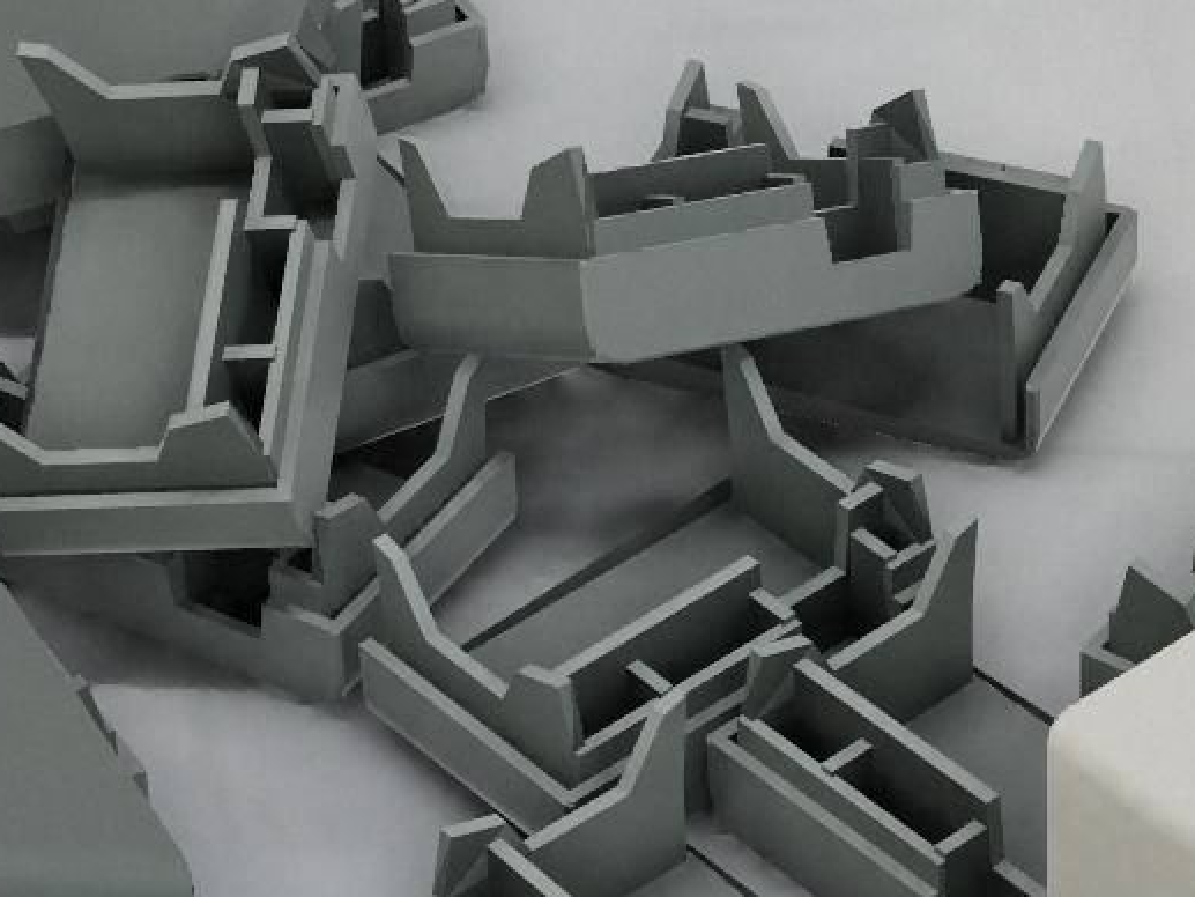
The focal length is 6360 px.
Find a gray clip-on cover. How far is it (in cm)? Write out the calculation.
Pixel: (629, 262)
Edge pixels: (388, 270), (945, 179)
Apparent span = √((945 - 388)² + (270 - 179)²) = 564 px
Real span ≈ 4.4 cm
Depth = focal length · real span / apparent span = 6360 · 4.4 / 564 = 49.6 cm
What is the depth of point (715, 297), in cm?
48.4
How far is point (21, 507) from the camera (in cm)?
47.8
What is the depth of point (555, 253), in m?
0.482
